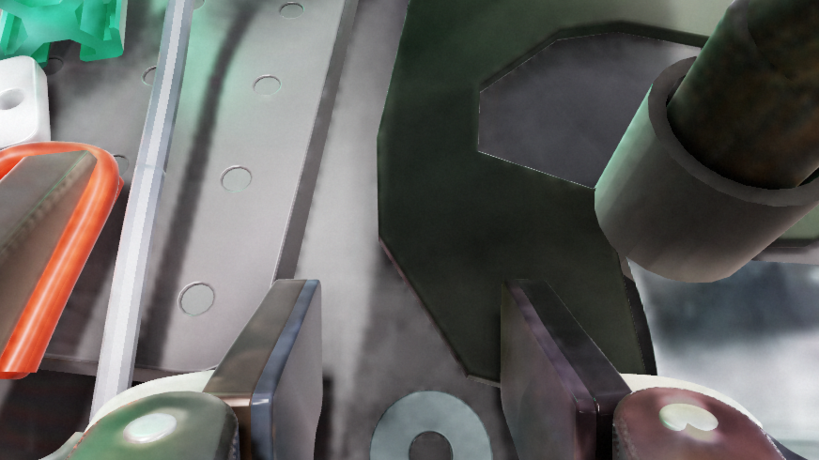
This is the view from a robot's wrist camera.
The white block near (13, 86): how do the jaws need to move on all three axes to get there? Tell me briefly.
83 mm left, 41 mm up and 34 mm forward.

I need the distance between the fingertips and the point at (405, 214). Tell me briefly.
Distance is 32 mm.

